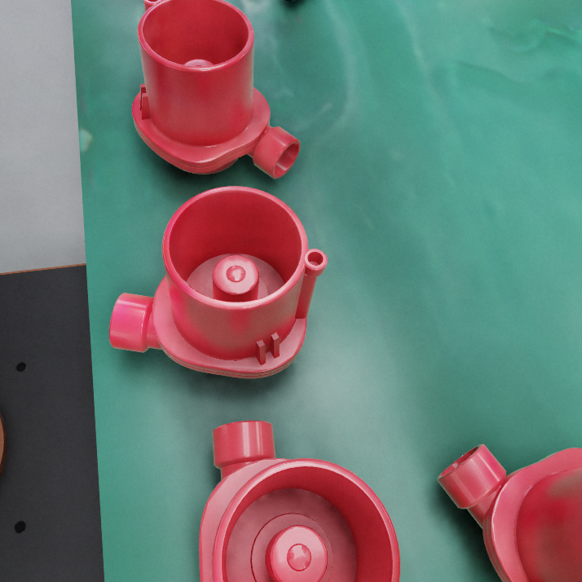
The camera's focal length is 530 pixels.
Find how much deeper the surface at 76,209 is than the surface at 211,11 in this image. 89.9 centimeters
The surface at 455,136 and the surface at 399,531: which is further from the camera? the surface at 455,136
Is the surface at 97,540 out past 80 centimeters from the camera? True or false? false
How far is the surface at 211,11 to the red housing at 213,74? 4.0 centimeters
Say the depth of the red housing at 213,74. 19.6 centimeters
